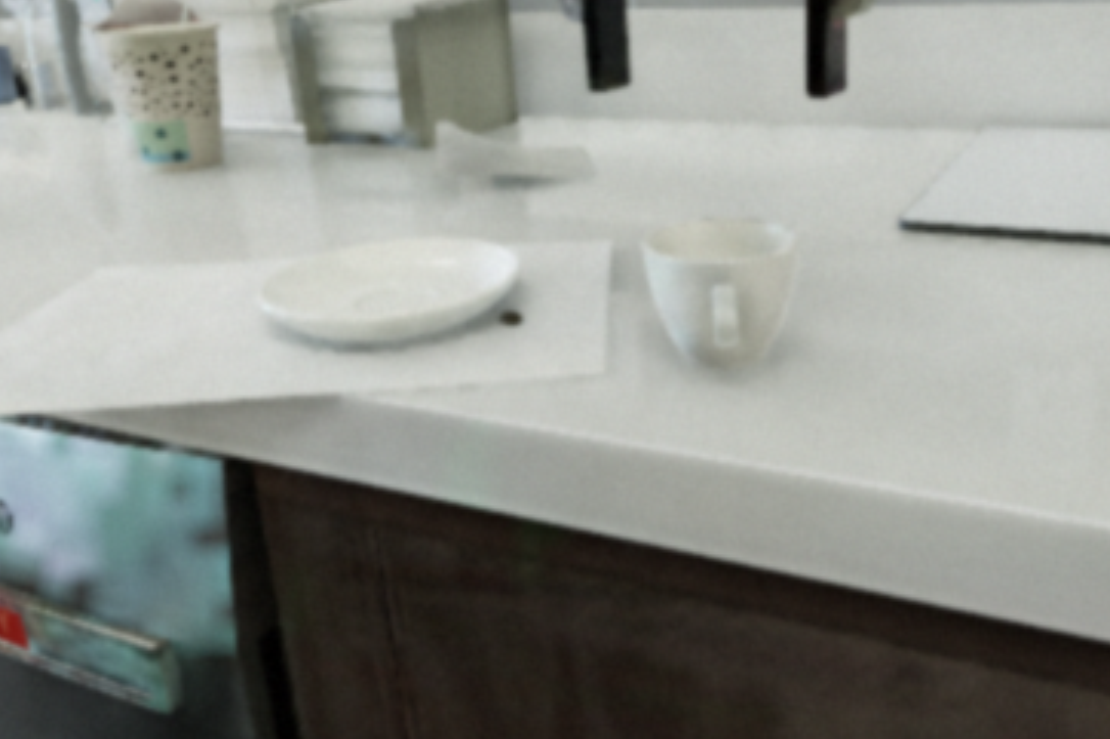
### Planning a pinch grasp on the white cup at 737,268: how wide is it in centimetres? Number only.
5.3

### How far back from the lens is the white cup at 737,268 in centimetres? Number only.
38.9

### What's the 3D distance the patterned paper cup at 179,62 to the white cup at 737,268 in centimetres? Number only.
61.8

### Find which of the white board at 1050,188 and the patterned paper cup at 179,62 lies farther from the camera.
patterned paper cup

